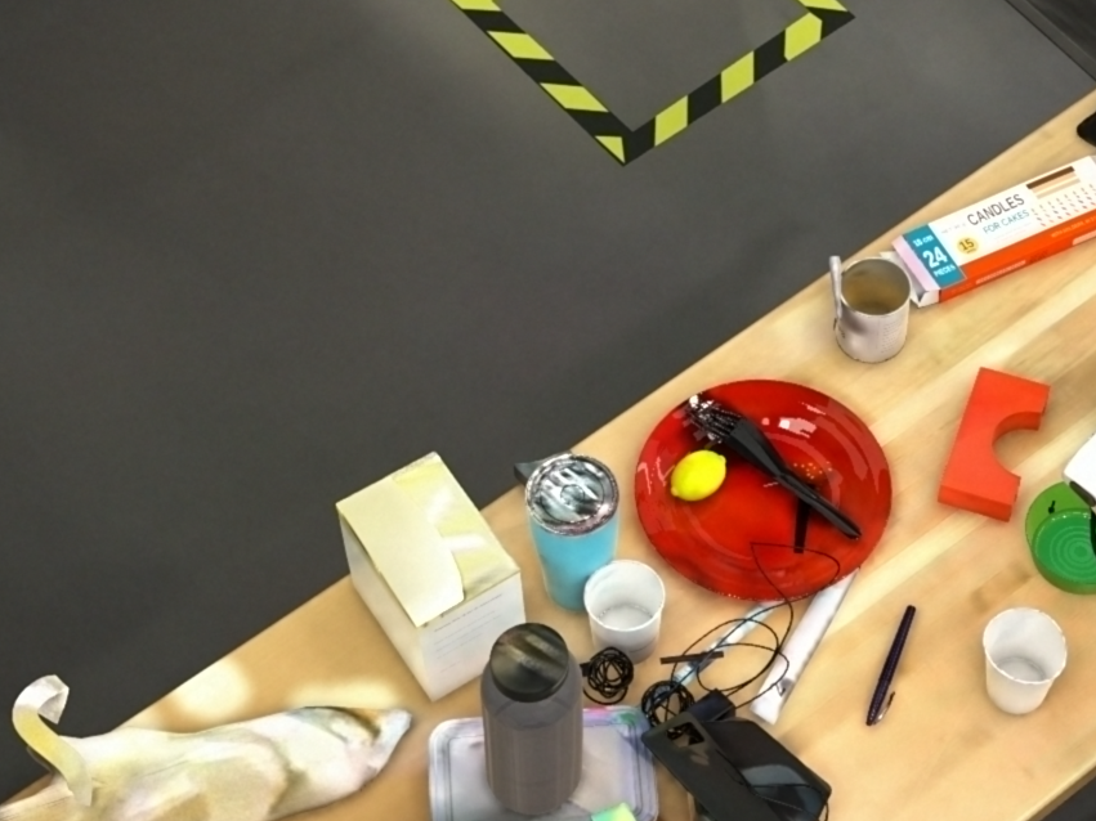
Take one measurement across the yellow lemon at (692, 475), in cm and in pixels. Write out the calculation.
Physical size ≈ 5.3 cm
Endpoints: (672, 475), (724, 475)
Size in the image = 724 - 672 = 52 px
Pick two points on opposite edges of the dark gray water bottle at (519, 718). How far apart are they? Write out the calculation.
Physical size ≈ 9.0 cm
Endpoints: (482, 718), (583, 718)
Size in the image = 583 - 482 = 101 px
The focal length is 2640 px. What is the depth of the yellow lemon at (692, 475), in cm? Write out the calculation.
Distance from the camera = focal length * physical size / size in the image = 2640 * 5.3 / 52 = 269.1 cm
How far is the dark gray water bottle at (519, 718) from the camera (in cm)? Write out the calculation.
Distance from the camera = focal length * physical size / size in the image = 2640 * 9.0 / 101 = 235.2 cm
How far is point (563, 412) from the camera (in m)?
3.962
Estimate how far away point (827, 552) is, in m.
2.643
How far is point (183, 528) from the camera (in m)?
3.874
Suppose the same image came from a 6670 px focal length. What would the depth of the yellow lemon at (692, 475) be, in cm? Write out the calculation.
Distance from the camera = focal length * physical size / size in the image = 6670 * 5.3 / 52 = 679.8 cm
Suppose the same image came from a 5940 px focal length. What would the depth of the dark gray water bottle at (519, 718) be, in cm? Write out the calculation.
Distance from the camera = focal length * physical size / size in the image = 5940 * 9.0 / 101 = 529.3 cm
